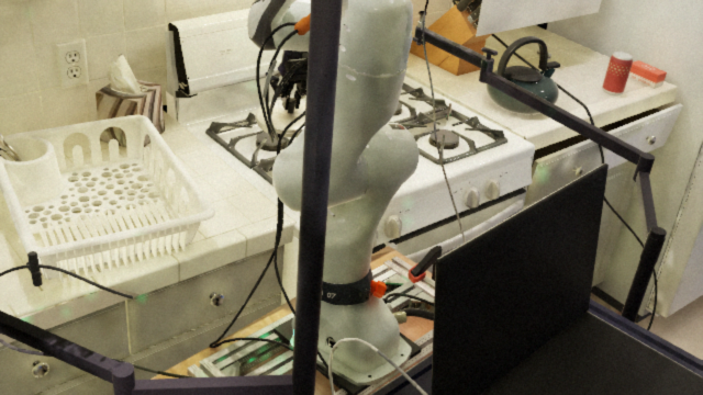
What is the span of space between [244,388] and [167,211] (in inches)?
31.49

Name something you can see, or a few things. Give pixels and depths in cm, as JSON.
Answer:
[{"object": "burner grate", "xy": [501, 140], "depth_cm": 210.2}, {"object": "tissue", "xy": [122, 79], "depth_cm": 184.9}, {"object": "white drying rack", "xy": [24, 194], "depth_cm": 163.8}]

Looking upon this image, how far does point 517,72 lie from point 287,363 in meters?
1.240

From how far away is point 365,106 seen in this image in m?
1.124

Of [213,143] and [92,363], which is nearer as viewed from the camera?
[92,363]

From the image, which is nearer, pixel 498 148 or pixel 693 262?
pixel 498 148

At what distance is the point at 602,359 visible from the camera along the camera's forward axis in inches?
45.12

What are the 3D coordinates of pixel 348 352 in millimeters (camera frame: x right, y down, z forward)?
(-5, 258, 1322)

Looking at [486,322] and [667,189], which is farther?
[667,189]

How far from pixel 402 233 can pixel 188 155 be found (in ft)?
1.790

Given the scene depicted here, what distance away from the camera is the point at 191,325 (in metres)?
1.688

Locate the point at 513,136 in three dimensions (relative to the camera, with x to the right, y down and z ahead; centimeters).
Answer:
(43.7, -16.4, 214.3)

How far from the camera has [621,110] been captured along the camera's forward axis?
2383mm

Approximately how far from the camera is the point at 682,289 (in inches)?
110.74

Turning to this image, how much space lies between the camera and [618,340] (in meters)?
1.185

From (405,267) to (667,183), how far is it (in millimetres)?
1455

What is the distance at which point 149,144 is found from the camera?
193.5 cm

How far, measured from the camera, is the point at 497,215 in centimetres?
207.8
